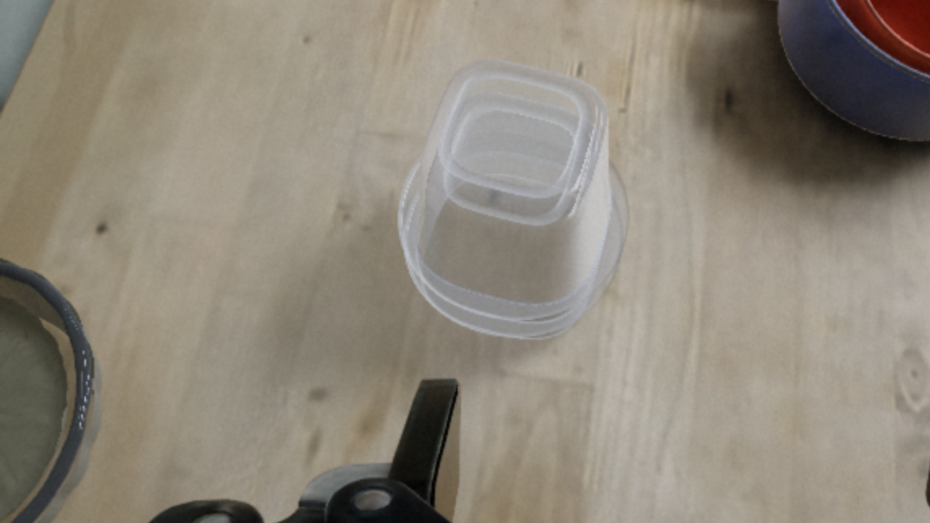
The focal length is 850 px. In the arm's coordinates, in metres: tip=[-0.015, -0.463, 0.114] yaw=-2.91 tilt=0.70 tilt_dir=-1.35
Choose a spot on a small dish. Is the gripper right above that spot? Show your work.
Small dish: pixel (39, 427)
Going straight down, the gripper lands at: (613, 500)
Error right in the image ≈ -0.184 m
Error up in the image ≈ 0.013 m
Image right, in the arm's axes = (cos(yaw), sin(yaw)) = (cos(-2.91), sin(-2.91)) = (-0.973, -0.230)
Image up, in the arm's axes = (-sin(yaw), cos(yaw)) = (0.230, -0.973)
Move = error right × image right + error up × image up = -0.184 × (-0.973, -0.230) + 0.013 × (0.230, -0.973) = (0.182, 0.030) m
Target = tip + move = (-0.015, -0.463) + (0.182, 0.030) = (0.167, -0.433) m
Length of the move = √(0.182² + 0.030²) = 0.184 m
Lined up (within 0.02 m)? 0.184 ≥ 0.02, so no
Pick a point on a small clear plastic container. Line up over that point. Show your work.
Small clear plastic container: pixel (542, 169)
Going straight down, the gripper lands at: (613, 500)
Error right in the image ≈ -0.029 m
Error up in the image ≈ 0.073 m
Image right, in the arm's axes = (cos(yaw), sin(yaw)) = (cos(-2.91), sin(-2.91)) = (-0.973, -0.230)
Image up, in the arm's axes = (-sin(yaw), cos(yaw)) = (0.230, -0.973)
Move = error right × image right + error up × image up = -0.029 × (-0.973, -0.230) + 0.073 × (0.230, -0.973) = (0.045, -0.064) m
Target = tip + move = (-0.015, -0.463) + (0.045, -0.064) = (0.030, -0.527) m
Length of the move = √(0.045² + (-0.064)²) = 0.078 m
Lined up before moving (within 0.02 m)? 0.078 ≥ 0.02, so no
